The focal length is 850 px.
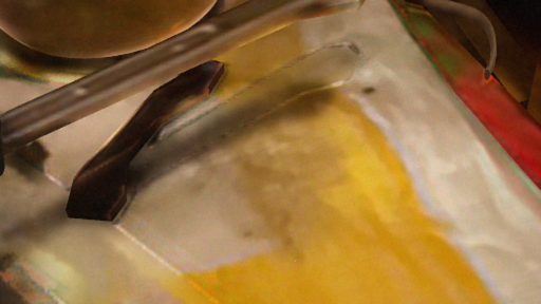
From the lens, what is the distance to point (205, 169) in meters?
0.23

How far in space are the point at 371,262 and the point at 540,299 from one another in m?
0.04

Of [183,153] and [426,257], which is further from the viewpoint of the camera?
[183,153]

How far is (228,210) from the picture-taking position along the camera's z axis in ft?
0.73

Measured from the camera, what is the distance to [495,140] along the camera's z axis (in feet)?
0.74

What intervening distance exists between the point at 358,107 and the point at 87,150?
0.261 feet

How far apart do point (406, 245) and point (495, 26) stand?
0.53 metres

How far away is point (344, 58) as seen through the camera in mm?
266

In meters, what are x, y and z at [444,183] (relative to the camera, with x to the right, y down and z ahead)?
(0.046, 0.008, 0.224)

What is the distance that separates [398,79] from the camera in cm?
25.5

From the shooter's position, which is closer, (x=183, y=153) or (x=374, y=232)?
(x=374, y=232)

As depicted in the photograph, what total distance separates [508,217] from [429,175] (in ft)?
0.08

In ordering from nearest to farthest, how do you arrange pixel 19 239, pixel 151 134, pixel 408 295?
pixel 408 295
pixel 19 239
pixel 151 134

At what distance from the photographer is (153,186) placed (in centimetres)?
23.2

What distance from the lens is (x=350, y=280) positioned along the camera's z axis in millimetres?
204

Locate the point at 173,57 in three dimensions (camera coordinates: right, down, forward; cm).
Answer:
(-2.2, -2.2, 19.4)

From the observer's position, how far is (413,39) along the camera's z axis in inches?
10.24
